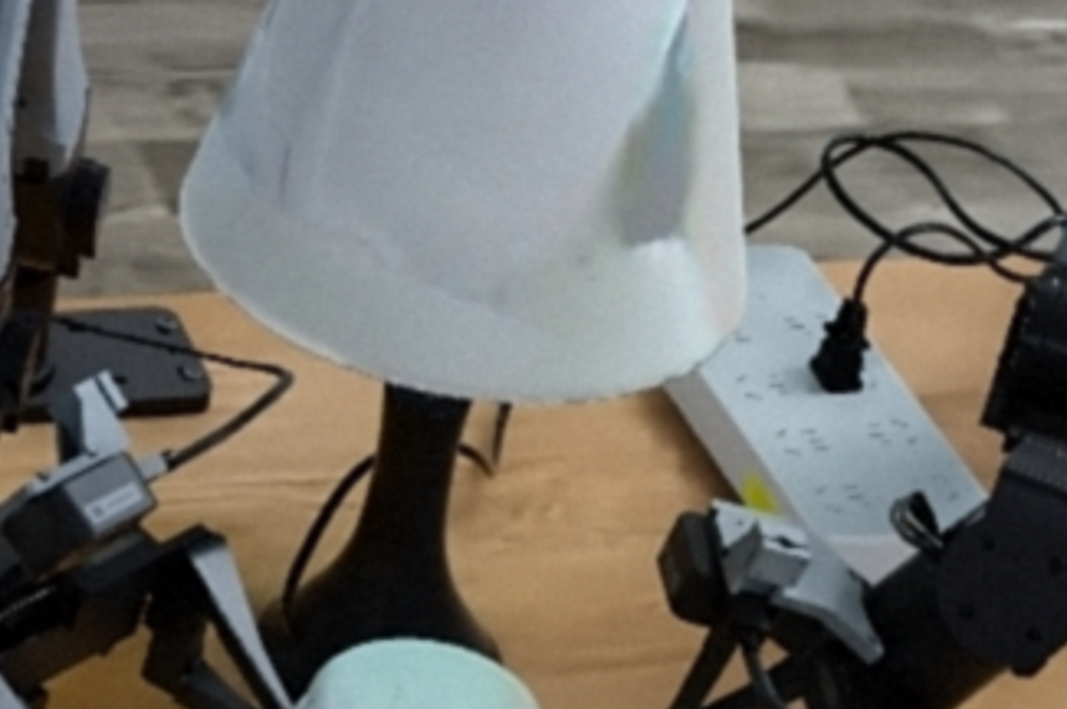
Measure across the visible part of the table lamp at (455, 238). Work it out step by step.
Actual size ≈ 21.0 cm
Endpoints: (190, 252), (741, 223)
Size in pixels = √((741 − 190)² + (252 − 223)²) = 552 px
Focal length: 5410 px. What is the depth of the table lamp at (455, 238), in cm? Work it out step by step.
Distance = focal length × actual size / size in pixels = 5410 × 21.0 / 552 = 205.8 cm
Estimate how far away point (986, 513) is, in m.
1.953
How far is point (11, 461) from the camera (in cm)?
228.1
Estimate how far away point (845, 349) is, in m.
2.371
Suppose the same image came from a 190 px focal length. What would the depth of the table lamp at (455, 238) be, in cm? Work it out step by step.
Distance = focal length × actual size / size in pixels = 190 × 21.0 / 552 = 7.2 cm
